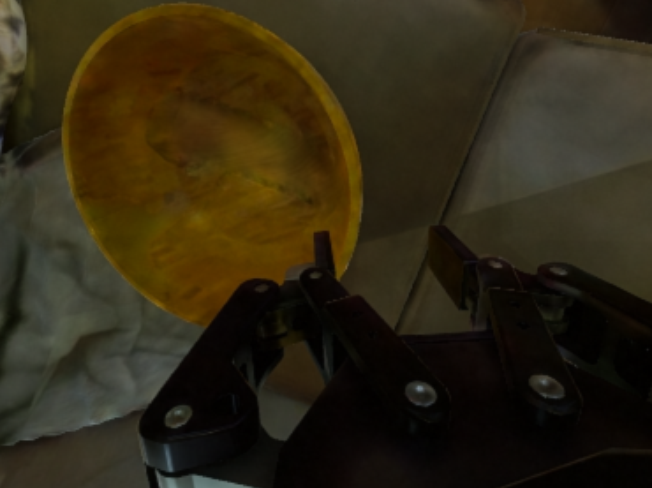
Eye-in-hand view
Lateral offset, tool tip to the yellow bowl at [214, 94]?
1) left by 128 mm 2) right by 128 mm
1

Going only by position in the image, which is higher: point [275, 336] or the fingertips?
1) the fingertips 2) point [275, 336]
1

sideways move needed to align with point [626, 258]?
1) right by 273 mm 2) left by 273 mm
1

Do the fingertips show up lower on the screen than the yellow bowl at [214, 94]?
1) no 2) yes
2

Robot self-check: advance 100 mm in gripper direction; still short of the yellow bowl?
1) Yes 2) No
1

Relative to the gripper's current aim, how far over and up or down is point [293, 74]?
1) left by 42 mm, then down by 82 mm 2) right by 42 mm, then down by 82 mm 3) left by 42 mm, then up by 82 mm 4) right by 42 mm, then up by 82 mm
3

